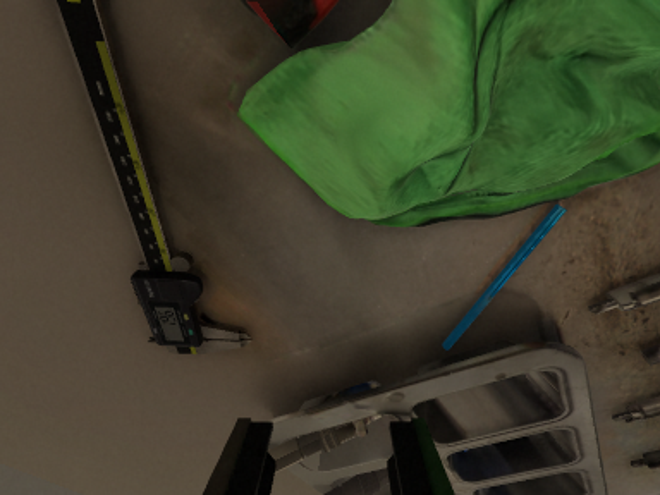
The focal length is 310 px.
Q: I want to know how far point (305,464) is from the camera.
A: 26.2 cm
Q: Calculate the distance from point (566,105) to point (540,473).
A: 30.2 cm
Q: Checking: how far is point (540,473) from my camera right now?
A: 26.1 cm
